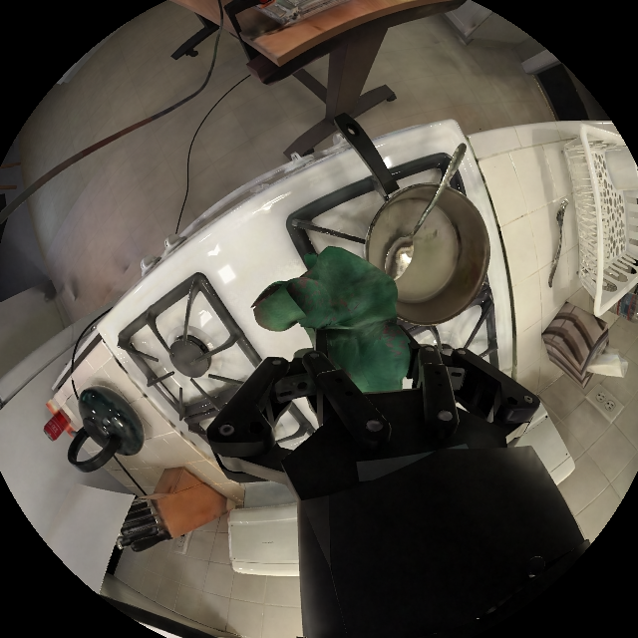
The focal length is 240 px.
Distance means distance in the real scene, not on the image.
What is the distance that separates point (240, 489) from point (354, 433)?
2.296 feet

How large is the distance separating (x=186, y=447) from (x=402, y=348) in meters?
0.59

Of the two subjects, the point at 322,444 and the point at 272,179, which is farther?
the point at 272,179

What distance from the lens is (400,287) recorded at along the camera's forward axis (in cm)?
31.5

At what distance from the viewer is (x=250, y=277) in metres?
0.34

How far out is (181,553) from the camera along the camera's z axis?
17.36 inches

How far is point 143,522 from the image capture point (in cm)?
30.8

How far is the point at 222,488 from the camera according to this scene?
557mm

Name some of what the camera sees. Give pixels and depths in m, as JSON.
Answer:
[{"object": "knife block", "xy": [179, 485], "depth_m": 0.460}, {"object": "striped tissue box", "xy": [573, 341], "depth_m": 0.288}, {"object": "white dish rack", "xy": [590, 287], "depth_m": 0.262}, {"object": "stove grate", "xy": [313, 209], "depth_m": 0.295}, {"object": "kettle", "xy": [129, 441], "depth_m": 0.381}]

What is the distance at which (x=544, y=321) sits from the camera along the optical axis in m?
0.36

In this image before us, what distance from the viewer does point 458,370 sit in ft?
0.37

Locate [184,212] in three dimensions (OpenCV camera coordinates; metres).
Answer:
(-0.733, -0.581, 1.106)

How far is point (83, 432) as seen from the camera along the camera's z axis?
1.180 feet

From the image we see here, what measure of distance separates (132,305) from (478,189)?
60.7cm

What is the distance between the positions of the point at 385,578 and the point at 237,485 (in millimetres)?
711

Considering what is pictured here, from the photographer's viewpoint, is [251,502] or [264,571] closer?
[264,571]

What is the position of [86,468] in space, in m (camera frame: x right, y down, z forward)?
(-0.476, 0.305, 0.264)

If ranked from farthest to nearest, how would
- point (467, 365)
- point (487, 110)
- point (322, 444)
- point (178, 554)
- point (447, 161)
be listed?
point (487, 110), point (178, 554), point (447, 161), point (467, 365), point (322, 444)
